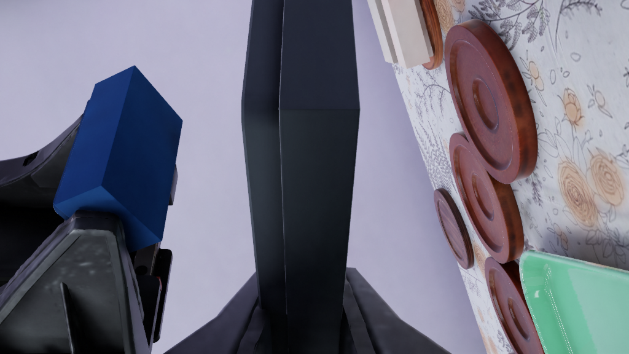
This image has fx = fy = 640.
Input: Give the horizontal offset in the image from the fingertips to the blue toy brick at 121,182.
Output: It comes to 6.1 cm left.
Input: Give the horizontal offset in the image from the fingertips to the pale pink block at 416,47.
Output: It comes to 8.3 cm right.
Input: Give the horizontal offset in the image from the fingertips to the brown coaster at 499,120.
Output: It comes to 12.1 cm right.
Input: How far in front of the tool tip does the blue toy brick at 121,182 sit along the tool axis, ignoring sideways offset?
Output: Looks like 6.0 cm.
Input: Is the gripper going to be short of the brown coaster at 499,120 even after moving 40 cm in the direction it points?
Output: no
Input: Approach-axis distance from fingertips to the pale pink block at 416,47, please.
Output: Around 32.6 cm forward.
